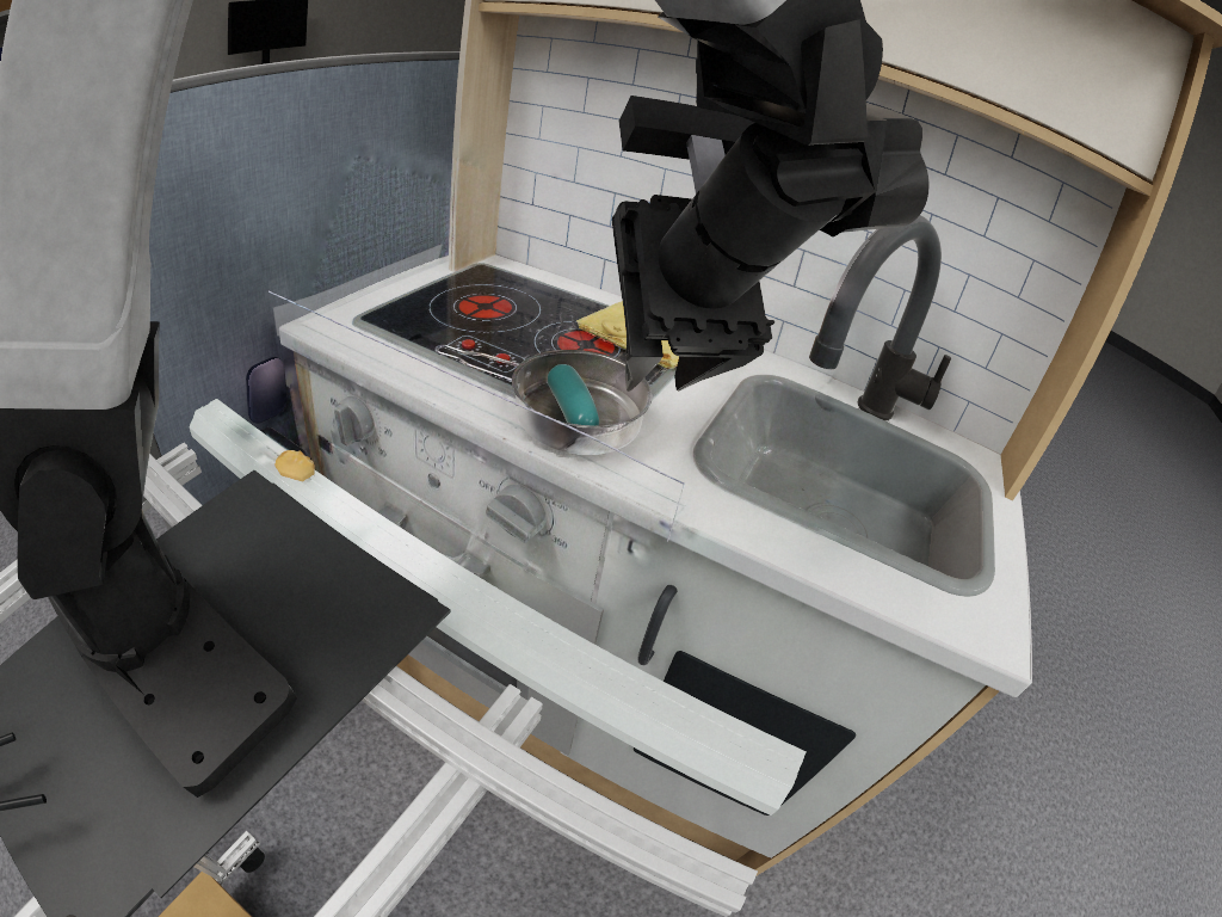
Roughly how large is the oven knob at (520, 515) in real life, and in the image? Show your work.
True size ≈ 4.1 cm
Endpoints: (498, 493), (538, 532)
Size in pixels = √((538 - 498)² + (532 - 493)²) = 56 px
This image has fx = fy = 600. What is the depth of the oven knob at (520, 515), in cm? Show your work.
Distance from the camera = focal length × true size / size in pixels = 600 × 4.1 / 56 = 43.9 cm
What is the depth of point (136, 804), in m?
0.170
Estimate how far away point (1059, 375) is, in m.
0.408
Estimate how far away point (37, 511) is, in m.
0.138
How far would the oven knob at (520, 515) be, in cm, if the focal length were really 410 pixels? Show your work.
Distance from the camera = focal length × true size / size in pixels = 410 × 4.1 / 56 = 30.0 cm
